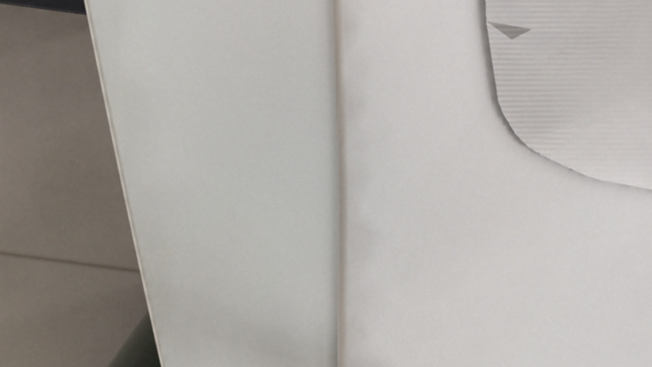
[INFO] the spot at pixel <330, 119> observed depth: 108 millimetres
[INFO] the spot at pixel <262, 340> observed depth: 119 millimetres
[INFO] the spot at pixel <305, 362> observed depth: 120 millimetres
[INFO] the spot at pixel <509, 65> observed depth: 100 millimetres
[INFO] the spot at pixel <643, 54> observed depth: 97 millimetres
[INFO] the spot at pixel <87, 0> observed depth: 106 millimetres
